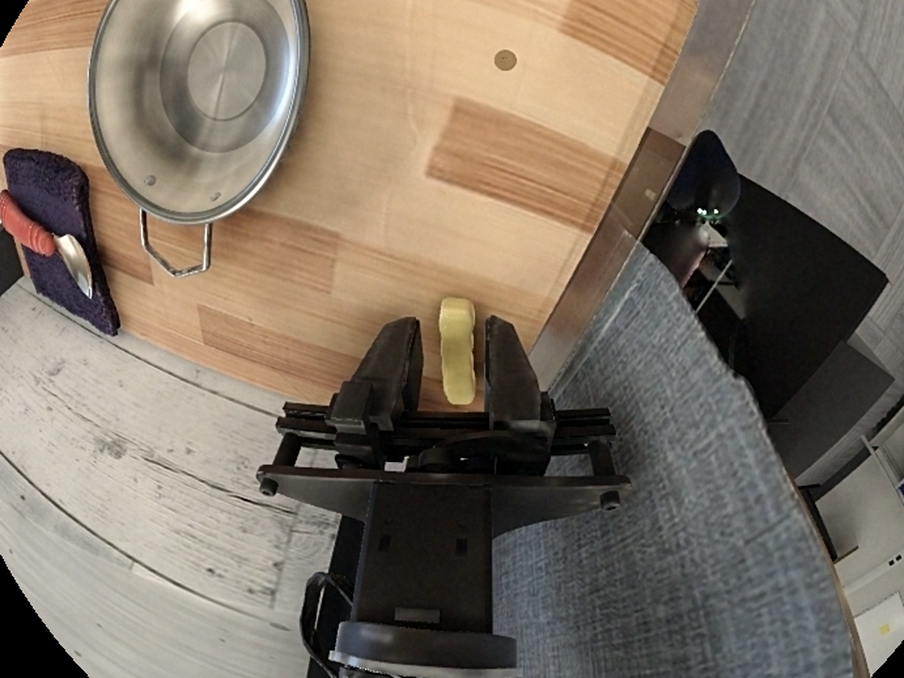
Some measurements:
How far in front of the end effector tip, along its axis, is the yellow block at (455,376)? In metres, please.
0.009 m

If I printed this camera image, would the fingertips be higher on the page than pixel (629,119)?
nope

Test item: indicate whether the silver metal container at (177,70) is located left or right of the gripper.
left

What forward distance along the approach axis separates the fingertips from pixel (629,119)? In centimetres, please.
1.8 cm

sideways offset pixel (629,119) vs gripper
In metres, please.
right 0.062 m

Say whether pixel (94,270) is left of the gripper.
yep

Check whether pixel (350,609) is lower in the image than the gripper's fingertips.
yep

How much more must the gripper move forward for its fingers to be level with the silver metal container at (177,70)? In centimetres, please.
1.4 cm

